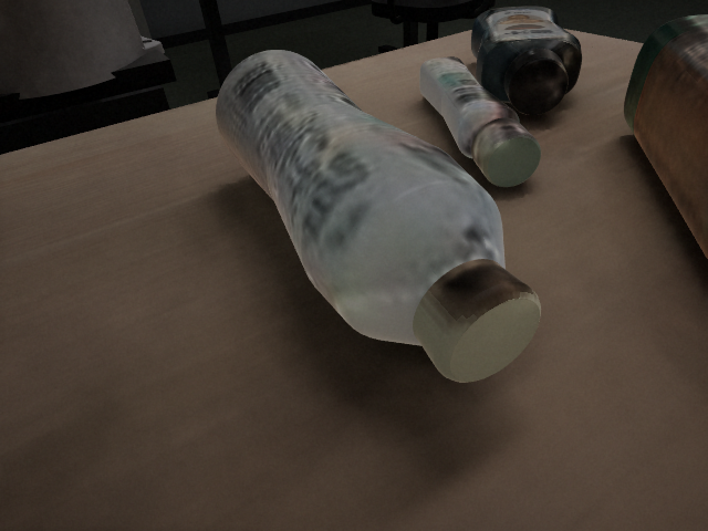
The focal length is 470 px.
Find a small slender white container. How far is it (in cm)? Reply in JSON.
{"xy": [474, 108], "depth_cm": 24.8}
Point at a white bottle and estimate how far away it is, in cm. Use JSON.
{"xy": [396, 193], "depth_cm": 12.5}
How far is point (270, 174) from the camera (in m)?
0.182
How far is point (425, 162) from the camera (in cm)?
13.4
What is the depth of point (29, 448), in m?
0.141
